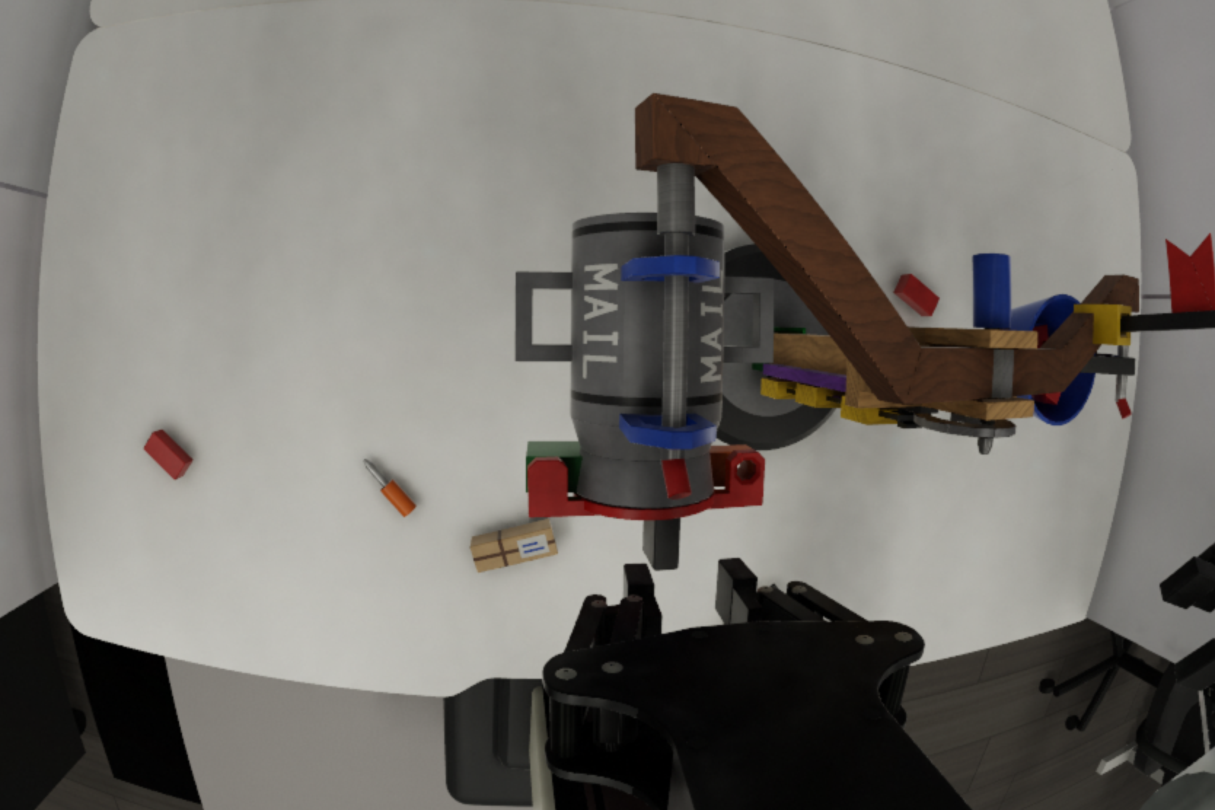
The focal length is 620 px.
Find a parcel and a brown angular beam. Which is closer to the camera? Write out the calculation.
Parcel: at (528, 547), depth ≈ 45.4 cm
Brown angular beam: at (688, 149), depth ≈ 16.6 cm
Comparison: 16.6 < 45.4
Closer to the camera: brown angular beam
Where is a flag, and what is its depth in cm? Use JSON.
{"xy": [1190, 281], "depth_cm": 18.0}
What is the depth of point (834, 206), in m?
0.482
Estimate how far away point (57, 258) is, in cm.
42.6
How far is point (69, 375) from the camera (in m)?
0.434
